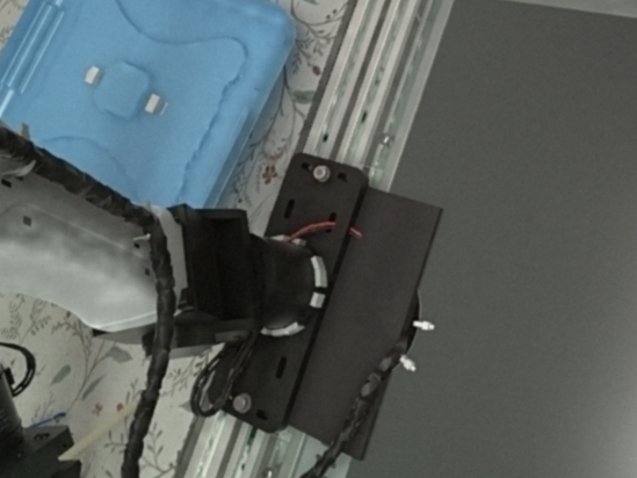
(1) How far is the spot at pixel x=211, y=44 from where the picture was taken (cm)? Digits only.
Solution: 66.1
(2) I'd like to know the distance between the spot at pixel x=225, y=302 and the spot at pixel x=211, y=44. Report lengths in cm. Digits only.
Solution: 26.7
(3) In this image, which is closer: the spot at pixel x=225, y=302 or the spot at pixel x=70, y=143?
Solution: spot at pixel x=225, y=302
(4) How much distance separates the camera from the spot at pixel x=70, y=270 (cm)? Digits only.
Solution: 35.9
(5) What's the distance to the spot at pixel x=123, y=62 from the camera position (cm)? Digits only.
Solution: 70.9
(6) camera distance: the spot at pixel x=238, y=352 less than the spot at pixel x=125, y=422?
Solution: yep
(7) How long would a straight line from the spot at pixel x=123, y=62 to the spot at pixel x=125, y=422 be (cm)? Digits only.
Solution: 31.9
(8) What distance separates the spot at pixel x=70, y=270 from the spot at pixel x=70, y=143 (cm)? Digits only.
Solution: 41.4
